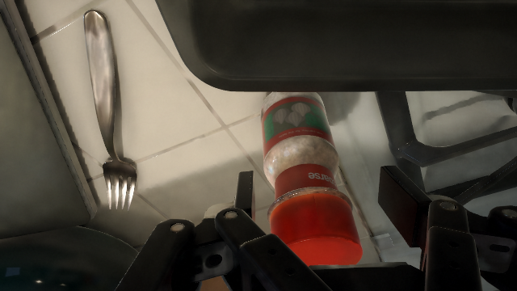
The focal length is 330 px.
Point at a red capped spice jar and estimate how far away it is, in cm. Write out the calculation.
Position in the image: (294, 169)
Edge pixels: (263, 159), (335, 147)
Span in pixels = sqrt((335 - 263)**2 + (159 - 147)**2) = 73 px
Actual span ~ 4.2 cm
Distance = focal length * actual span / span in pixels = 330 * 4.2 / 73 = 19.0 cm
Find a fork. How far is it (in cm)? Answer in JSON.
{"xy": [93, 27], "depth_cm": 18.3}
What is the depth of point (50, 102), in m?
0.210
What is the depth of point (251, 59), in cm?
13.7
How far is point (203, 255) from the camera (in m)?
0.112
